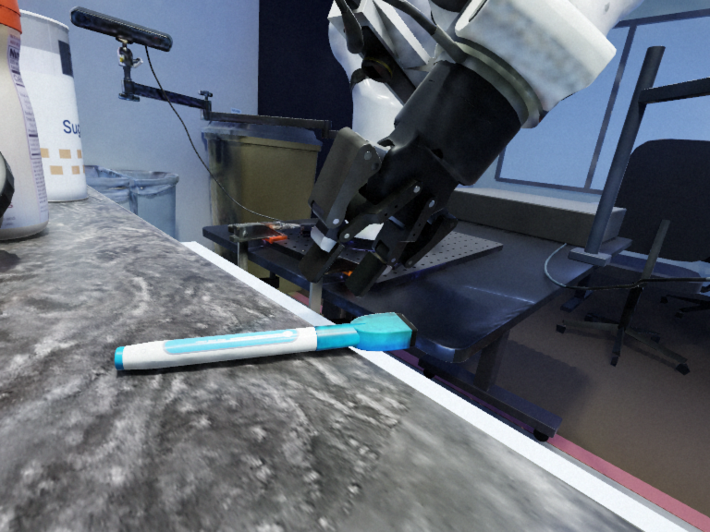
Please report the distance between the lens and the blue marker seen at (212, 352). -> around 137 mm
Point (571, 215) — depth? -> around 929 mm
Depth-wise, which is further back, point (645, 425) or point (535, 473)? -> point (645, 425)
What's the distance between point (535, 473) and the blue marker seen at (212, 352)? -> around 116 mm
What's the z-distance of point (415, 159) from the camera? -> around 240 mm
